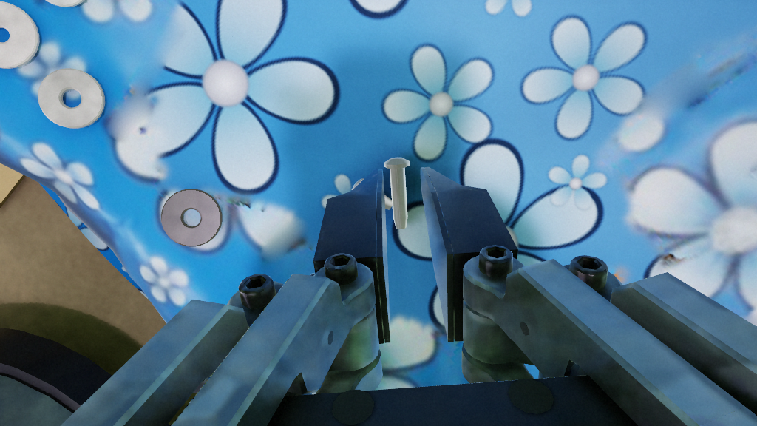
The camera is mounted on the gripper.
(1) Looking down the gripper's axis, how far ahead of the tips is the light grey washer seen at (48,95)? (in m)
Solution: 0.009m forward.
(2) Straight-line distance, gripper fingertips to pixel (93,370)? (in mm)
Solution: Roughly 368mm.
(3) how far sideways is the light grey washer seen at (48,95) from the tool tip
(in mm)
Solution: Roughly 106mm left.
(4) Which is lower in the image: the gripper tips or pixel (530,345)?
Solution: Pixel (530,345) is lower in the image.
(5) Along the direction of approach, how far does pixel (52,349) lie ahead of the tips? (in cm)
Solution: Around 14.9cm to go.
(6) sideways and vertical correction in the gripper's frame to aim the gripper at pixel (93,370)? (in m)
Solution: The gripper should go 0.244m left and 0.234m down.
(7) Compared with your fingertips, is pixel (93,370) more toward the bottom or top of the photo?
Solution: Pixel (93,370) is nearer the bottom of the photo than the fingertips.
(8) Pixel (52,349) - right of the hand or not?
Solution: nope
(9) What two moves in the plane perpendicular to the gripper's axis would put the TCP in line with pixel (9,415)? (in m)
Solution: Move 0.261m left and 0.212m down.
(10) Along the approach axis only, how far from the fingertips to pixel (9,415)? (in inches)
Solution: About 3.3in along the axis.
